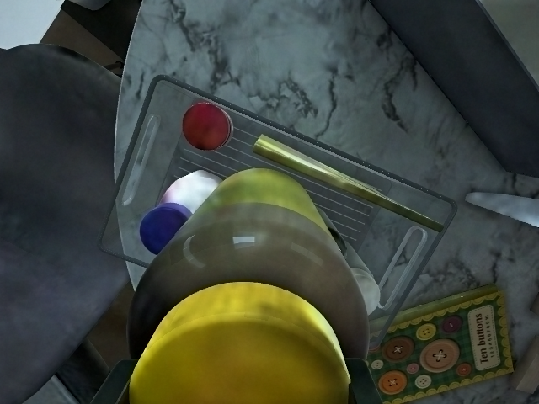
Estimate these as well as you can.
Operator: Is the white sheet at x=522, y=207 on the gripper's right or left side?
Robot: right
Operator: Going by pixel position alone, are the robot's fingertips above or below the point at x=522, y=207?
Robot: below
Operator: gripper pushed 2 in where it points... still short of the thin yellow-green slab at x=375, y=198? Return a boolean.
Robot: true
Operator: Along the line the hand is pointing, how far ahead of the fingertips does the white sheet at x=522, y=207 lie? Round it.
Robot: 9 in
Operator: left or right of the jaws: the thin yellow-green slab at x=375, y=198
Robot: right
